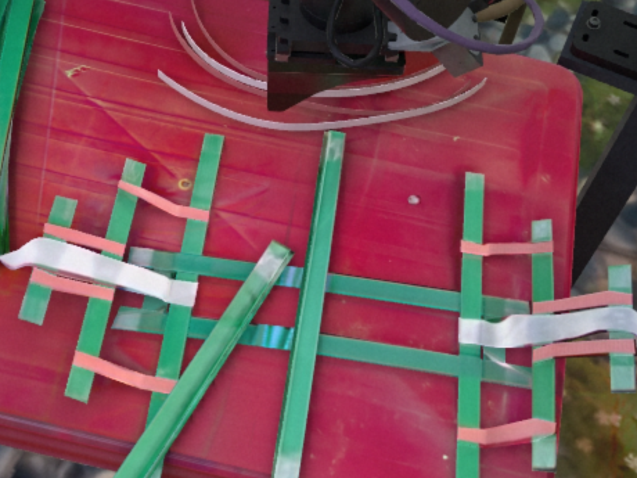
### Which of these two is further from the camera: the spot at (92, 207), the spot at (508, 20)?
The spot at (508, 20).

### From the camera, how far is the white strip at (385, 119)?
About 88.3 centimeters.

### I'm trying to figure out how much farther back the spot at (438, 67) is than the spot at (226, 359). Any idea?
About 15.2 centimeters.

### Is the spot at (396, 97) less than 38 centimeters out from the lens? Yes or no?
No.

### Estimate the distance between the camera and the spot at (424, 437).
About 74.3 centimeters.

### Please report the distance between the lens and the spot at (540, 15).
About 69.2 centimeters.

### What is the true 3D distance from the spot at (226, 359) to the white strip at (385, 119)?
About 25.9 centimeters.

